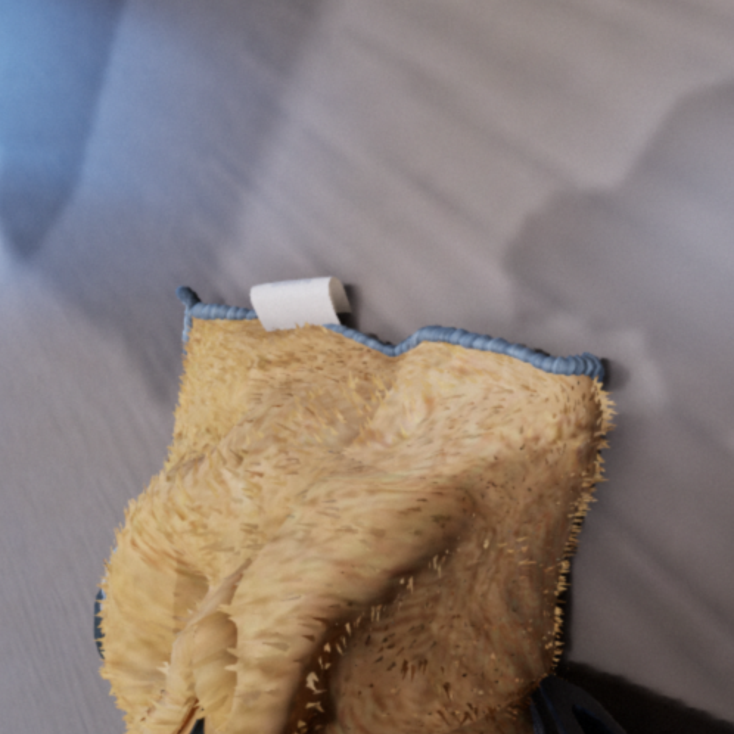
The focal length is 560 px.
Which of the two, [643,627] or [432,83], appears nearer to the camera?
[643,627]

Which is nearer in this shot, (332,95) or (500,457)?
(500,457)

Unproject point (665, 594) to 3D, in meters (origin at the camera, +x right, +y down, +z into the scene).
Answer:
(0.045, 0.035, 0.083)

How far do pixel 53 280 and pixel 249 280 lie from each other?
4.75 inches

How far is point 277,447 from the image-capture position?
0.093m

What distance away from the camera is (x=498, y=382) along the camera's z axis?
0.083m

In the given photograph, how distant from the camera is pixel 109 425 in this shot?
19.9 cm

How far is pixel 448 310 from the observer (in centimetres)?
10.6

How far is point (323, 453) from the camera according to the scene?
8.8 centimetres

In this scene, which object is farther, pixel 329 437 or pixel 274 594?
pixel 329 437

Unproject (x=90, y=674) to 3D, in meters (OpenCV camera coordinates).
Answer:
(-0.107, 0.119, 0.221)

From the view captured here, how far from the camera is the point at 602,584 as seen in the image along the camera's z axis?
0.090 m

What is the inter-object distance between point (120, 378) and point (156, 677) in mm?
117

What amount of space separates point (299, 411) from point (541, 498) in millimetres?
43

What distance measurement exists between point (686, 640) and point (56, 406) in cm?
22.6

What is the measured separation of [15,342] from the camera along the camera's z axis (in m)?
0.253

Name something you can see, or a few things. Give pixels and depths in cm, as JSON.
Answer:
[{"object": "orange cloth", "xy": [350, 668], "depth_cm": 7.0}]

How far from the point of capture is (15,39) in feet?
0.767
